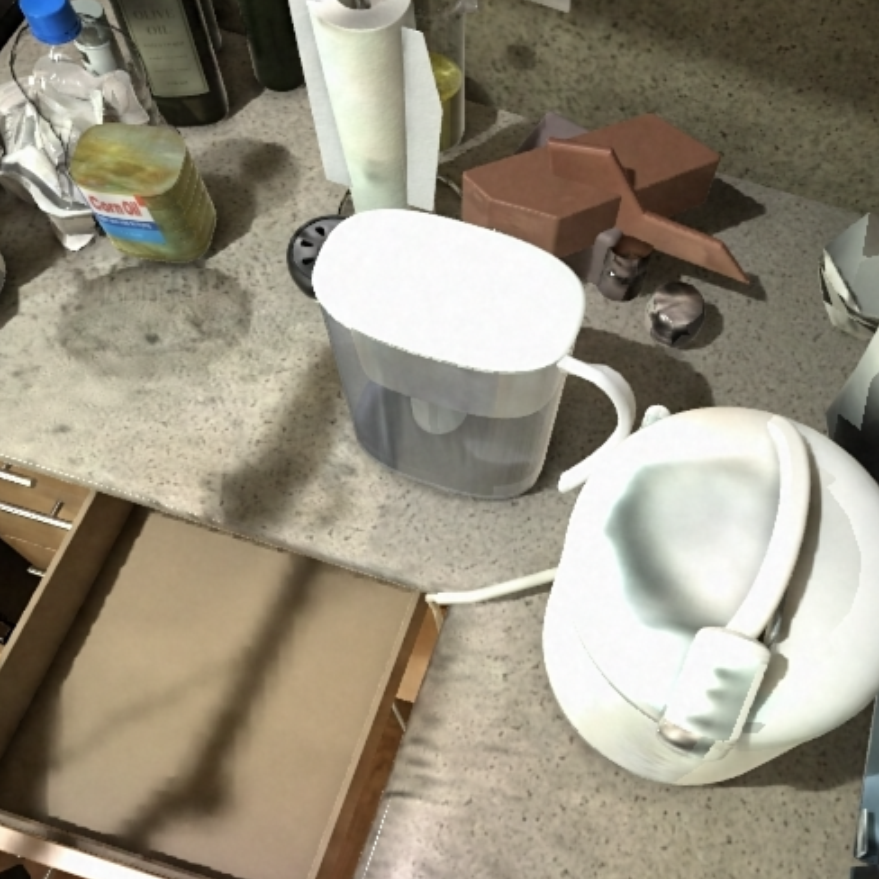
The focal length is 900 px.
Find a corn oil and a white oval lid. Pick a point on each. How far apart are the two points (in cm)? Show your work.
Corn oil: at (119, 139), depth ≈ 81.9 cm
White oval lid: at (498, 308), depth ≈ 68.7 cm
Offset across the image ≈ 39.7 cm
Depth offset = 81.9 - 68.7 = 13.2 cm
Straight-line distance = √(offset across the image² + depth offset²) = √(39.7² + 13.2²) = 41.8 cm
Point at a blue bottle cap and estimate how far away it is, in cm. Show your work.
Pixel: (45, 2)
Edges: (29, 25), (71, 3)
Size in pixels = √((71 - 29)² + (25 - 3)²) = 47 px
True size ≈ 3.9 cm
Depth = focal length × true size / size in pixels = 900 × 3.9 / 47 = 74.7 cm
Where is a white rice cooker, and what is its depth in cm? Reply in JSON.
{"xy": [755, 519], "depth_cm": 63.3}
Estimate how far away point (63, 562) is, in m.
0.91
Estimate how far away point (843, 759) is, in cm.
83.1
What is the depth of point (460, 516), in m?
0.89
